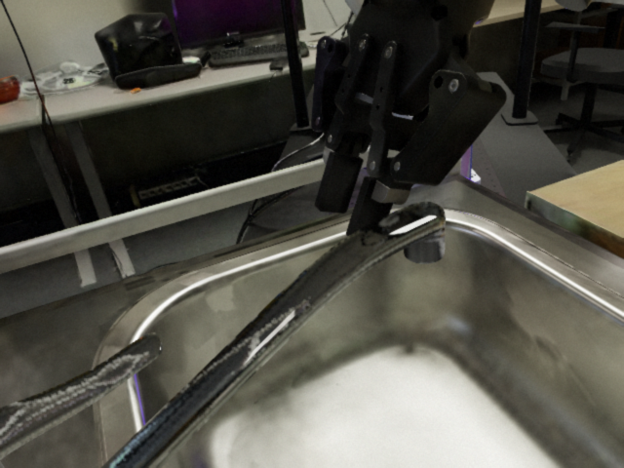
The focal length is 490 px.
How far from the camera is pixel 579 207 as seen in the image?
50.3 centimetres

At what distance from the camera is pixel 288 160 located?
111.1 cm

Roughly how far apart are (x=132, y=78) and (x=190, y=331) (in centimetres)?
175.1

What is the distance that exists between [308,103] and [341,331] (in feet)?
3.459

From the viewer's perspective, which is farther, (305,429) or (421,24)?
(305,429)

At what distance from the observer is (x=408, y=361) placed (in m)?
0.547

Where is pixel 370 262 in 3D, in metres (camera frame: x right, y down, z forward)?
(0.030, 0.014, 0.245)

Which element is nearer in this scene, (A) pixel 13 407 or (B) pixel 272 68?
(A) pixel 13 407

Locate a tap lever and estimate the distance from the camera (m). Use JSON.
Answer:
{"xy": [85, 390], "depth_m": 0.216}

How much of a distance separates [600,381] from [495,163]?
0.663 m

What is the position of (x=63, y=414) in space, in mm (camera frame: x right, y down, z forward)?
(-107, 78, 209)

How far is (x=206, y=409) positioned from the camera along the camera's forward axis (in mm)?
238

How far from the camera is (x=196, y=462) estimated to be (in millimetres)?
450

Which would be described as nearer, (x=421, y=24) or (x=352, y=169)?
(x=421, y=24)

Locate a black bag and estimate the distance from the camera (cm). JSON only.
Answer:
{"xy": [171, 68], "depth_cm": 198.1}

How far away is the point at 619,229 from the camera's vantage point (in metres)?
0.461

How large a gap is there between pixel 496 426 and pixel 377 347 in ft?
0.488

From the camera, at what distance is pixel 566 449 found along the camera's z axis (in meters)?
0.430

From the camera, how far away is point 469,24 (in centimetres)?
22.9
